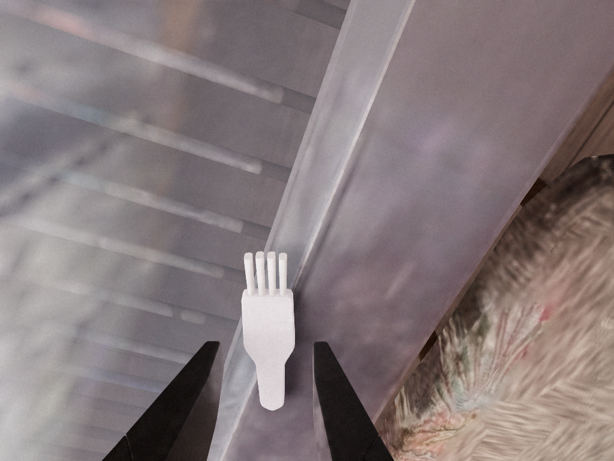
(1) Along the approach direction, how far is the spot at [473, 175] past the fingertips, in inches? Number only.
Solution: 0.4
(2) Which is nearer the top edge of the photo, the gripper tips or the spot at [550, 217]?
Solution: The spot at [550, 217]
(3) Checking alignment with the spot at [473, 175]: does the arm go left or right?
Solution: right
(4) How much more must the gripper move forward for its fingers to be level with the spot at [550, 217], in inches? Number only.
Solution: 4.4
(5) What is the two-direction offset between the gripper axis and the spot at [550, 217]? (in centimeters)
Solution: right by 14.7 and down by 1.7
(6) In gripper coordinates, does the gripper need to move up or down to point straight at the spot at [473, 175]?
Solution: up
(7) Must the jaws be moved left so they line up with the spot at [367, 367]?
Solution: No
